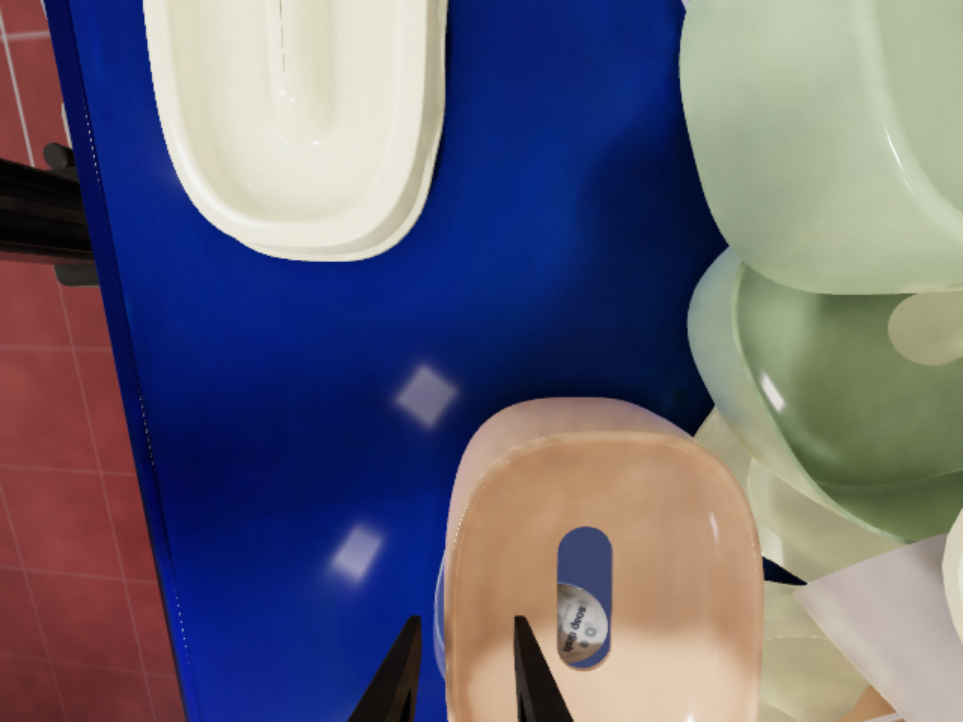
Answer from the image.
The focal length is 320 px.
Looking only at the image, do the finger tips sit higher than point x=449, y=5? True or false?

False.

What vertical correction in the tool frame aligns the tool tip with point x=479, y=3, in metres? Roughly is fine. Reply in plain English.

The up/down offset of point x=479, y=3 from the tool axis, in the tool frame, is 0.19 m up.

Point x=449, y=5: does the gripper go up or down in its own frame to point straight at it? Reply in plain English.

To aim directly at point x=449, y=5, the end effector must shift, in its own frame, up.

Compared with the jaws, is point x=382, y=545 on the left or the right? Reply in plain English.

Point x=382, y=545 lies to the gripper's left.

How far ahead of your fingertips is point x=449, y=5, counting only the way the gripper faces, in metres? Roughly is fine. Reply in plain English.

Ignoring sideways offset, point x=449, y=5 is ahead of the fingertips along the tool axis by 0.06 m.

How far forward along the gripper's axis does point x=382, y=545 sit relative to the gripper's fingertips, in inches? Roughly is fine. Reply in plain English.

For the fingertips to be even with point x=382, y=545, the arm must advance 2 in.

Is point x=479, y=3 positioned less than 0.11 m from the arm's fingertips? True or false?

false

